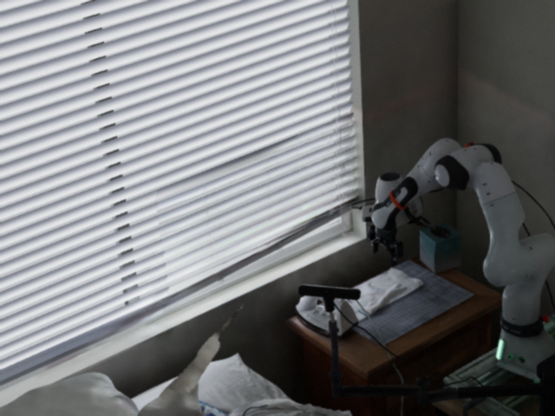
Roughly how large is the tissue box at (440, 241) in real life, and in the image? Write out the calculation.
Actual size ≈ 17.9 cm
Edges: (440, 223), (440, 271)
Apparent size = 271 - 223 = 48 px
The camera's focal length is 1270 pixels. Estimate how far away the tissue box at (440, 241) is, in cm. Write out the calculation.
Distance = focal length · actual size / apparent size = 1270 · 17.9 / 48 = 473.6 cm
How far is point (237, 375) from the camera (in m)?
4.046
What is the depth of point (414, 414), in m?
4.391
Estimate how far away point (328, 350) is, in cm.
421.8
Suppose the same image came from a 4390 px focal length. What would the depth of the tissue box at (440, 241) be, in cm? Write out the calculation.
Distance = focal length · actual size / apparent size = 4390 · 17.9 / 48 = 1637.1 cm
